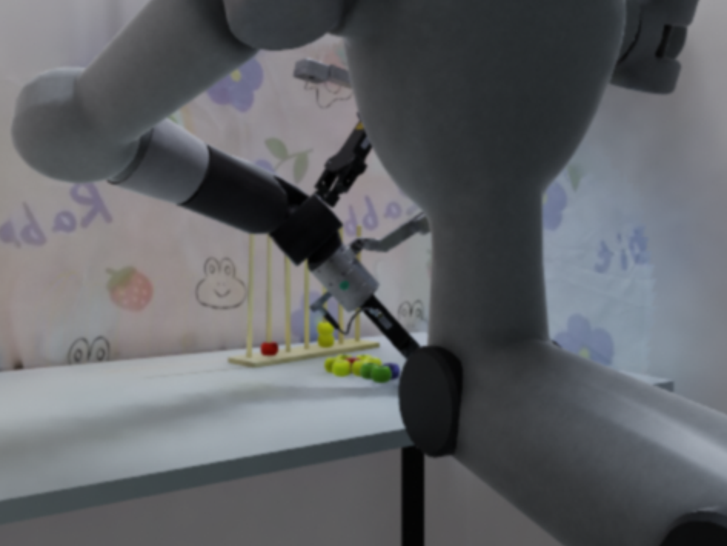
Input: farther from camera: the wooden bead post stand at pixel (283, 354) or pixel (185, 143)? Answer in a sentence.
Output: Looking at the wooden bead post stand at pixel (283, 354) and pixel (185, 143), the one further back is the wooden bead post stand at pixel (283, 354).
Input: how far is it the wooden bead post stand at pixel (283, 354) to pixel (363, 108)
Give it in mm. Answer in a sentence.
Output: The estimated distance from pixel (363, 108) to the wooden bead post stand at pixel (283, 354) is 640 mm.
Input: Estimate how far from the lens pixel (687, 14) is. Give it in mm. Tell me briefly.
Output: Pixel (687, 14) sits 924 mm from the camera.
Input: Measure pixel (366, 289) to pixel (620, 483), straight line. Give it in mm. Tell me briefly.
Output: The distance separating pixel (366, 289) and pixel (620, 483) is roughly 547 mm.
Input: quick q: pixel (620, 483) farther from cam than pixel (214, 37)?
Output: no
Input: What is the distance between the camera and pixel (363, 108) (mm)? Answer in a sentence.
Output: Judging by eye, pixel (363, 108) is 826 mm from the camera.
